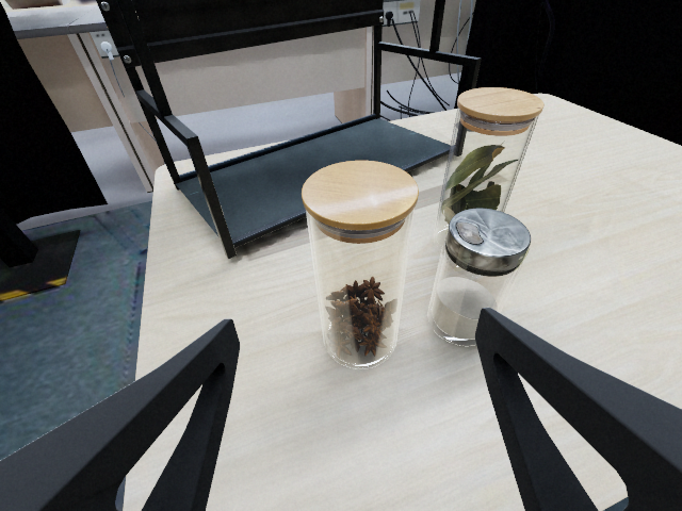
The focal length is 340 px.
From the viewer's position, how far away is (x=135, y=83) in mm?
402

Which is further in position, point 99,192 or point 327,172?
point 99,192

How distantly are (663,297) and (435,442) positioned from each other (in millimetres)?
271

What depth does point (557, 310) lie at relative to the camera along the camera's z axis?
0.315 m

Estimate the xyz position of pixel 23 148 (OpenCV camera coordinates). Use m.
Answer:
(-1.081, -0.365, 1.149)

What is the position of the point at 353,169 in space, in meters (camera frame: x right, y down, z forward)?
(0.008, -0.054, 0.213)

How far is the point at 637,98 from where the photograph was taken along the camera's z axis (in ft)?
3.864

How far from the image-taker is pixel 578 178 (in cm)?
47.9

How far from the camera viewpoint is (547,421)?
245 millimetres

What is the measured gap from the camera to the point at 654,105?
113.2 centimetres

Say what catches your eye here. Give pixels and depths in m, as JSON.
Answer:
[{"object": "tall clear glass jar", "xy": [361, 276], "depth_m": 0.201}, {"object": "small clear glass jar", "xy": [456, 306], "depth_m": 0.261}]

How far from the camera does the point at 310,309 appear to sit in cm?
32.8

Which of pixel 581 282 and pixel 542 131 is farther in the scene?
pixel 542 131

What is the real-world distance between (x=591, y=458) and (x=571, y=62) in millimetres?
1679

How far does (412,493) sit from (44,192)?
1.602 metres

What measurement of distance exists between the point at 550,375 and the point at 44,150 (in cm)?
159.2

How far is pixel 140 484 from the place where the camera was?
0.226 metres

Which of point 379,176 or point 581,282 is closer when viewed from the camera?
point 379,176
